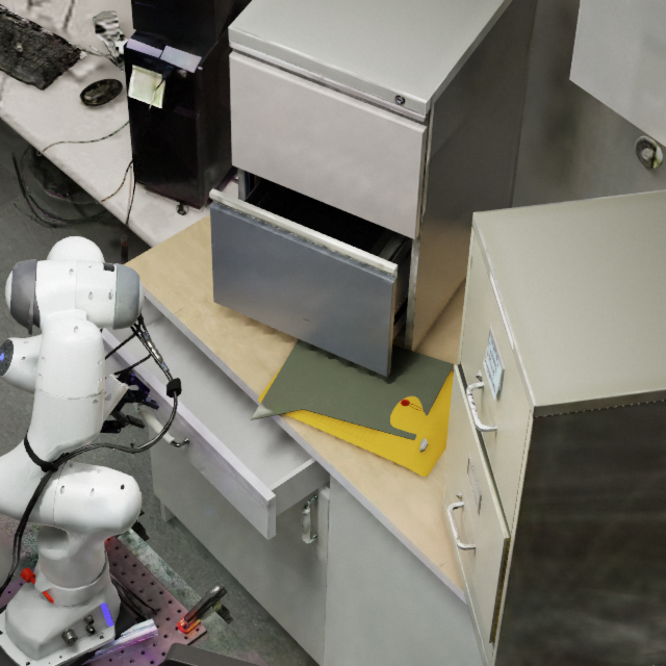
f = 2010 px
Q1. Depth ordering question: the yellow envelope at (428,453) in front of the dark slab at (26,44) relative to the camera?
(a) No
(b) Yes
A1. (b)

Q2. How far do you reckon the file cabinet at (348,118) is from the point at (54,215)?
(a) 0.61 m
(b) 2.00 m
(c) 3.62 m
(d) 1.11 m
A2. (b)

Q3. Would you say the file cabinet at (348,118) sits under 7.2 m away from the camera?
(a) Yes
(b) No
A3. (a)

